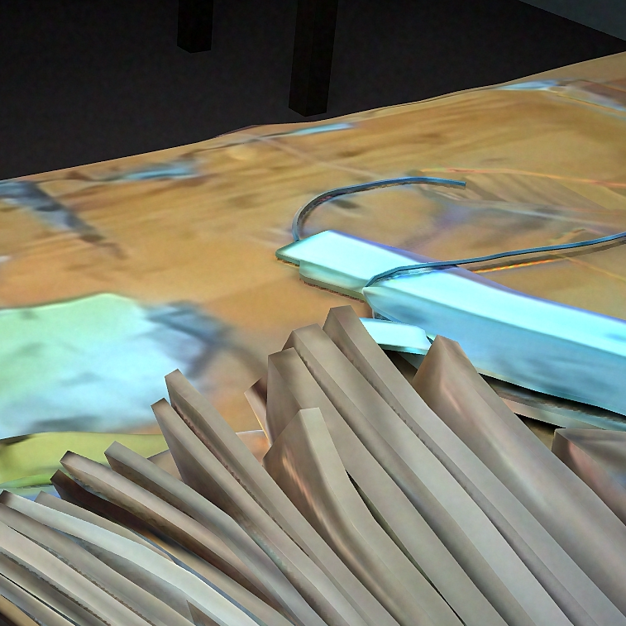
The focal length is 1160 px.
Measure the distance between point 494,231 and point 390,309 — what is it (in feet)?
0.282

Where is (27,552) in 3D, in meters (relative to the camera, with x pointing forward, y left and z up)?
(0.200, 0.049, -0.042)

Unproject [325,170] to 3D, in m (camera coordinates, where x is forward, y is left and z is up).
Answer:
(0.450, -0.005, 0.055)

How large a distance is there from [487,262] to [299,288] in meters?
0.070

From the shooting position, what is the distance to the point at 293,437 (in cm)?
22.8

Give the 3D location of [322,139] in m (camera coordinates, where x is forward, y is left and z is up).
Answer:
(0.478, -0.004, 0.072)

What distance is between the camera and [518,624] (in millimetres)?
193

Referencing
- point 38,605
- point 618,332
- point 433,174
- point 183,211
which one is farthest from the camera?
point 433,174

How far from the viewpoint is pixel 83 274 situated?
0.362 m

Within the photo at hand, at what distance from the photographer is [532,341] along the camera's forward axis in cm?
33.7

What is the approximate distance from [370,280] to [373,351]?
0.434 ft

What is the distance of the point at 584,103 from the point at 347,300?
23.9 centimetres

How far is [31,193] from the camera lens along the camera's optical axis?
16.10 inches

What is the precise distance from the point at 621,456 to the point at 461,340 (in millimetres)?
86

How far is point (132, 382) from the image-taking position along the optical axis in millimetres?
314

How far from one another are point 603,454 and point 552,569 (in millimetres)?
61

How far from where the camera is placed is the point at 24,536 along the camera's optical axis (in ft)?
0.668

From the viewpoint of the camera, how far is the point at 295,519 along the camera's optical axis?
0.200 metres

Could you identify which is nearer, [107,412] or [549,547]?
[549,547]

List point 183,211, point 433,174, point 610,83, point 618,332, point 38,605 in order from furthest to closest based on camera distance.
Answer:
1. point 610,83
2. point 433,174
3. point 183,211
4. point 618,332
5. point 38,605

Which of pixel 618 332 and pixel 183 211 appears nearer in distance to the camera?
pixel 618 332

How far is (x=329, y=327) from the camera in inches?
9.82

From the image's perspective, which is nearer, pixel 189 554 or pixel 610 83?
pixel 189 554
